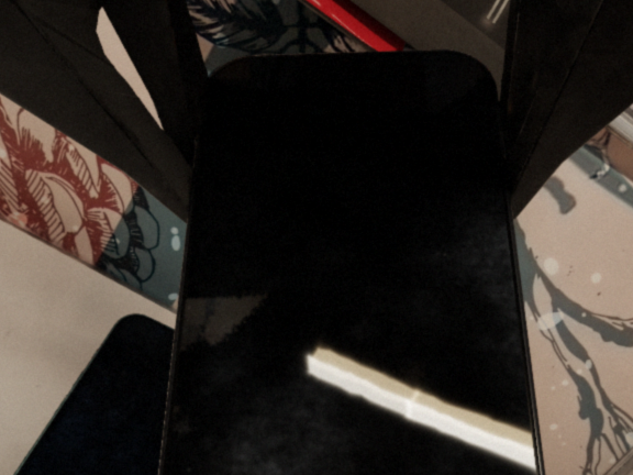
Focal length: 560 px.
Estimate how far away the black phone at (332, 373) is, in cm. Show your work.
Physical span ≈ 7.1 cm
Endpoints: (169, 373), (532, 373)
Apparent span = 532 - 169 = 363 px
Depth = focal length · physical span / apparent span = 560 · 7.1 / 363 = 11.0 cm
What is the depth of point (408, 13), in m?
0.368
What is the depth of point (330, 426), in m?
0.107
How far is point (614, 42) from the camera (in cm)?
8.2
